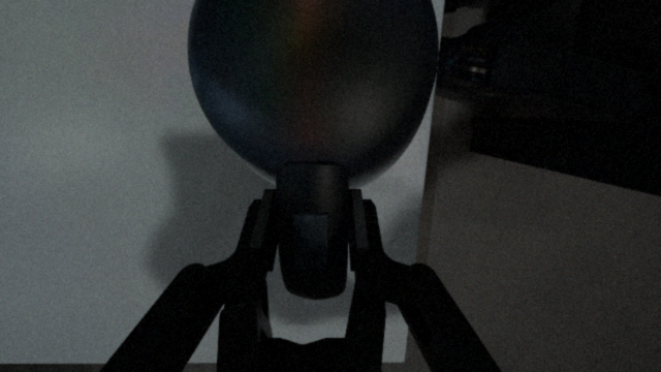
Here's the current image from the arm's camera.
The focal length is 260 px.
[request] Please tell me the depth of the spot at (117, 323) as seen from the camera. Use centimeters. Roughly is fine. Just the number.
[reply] 39
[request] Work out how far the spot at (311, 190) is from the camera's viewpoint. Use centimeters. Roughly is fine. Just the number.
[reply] 12
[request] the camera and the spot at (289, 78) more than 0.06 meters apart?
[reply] Yes
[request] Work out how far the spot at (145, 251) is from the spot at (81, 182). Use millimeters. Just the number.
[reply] 119
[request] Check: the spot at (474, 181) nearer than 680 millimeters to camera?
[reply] No
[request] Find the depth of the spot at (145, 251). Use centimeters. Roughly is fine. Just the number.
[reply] 36
